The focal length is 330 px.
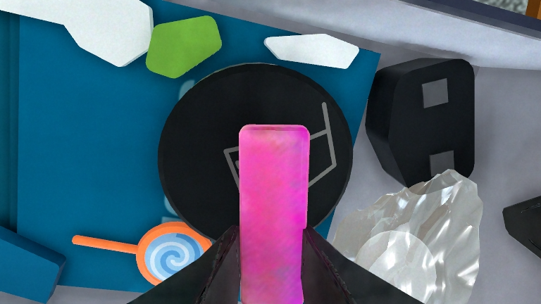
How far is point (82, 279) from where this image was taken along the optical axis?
185 millimetres

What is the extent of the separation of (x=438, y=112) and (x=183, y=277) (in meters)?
0.145

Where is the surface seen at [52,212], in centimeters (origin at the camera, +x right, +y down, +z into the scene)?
(-11.4, 3.2, 17.2)

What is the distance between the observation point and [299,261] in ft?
0.369

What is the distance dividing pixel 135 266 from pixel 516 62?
0.715ft

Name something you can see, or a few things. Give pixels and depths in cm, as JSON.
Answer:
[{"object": "flat white polygon", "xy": [319, 49], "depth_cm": 15.5}, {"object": "flat green polygon", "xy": [175, 40], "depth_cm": 14.4}, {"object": "black block", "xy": [422, 110], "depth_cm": 16.0}]

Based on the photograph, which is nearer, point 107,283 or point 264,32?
point 264,32

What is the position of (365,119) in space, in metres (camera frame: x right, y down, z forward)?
(0.055, -0.018, 0.188)

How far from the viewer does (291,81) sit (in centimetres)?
14.7

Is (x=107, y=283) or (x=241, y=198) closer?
(x=241, y=198)

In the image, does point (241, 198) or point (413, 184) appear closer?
point (241, 198)

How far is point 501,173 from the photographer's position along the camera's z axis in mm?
166

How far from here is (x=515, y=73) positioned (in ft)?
0.548

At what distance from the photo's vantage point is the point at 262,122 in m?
0.151

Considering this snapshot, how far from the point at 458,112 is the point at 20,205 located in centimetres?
22.7

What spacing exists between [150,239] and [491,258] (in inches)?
6.89

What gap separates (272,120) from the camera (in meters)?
0.151

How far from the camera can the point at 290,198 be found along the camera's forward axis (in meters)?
0.107
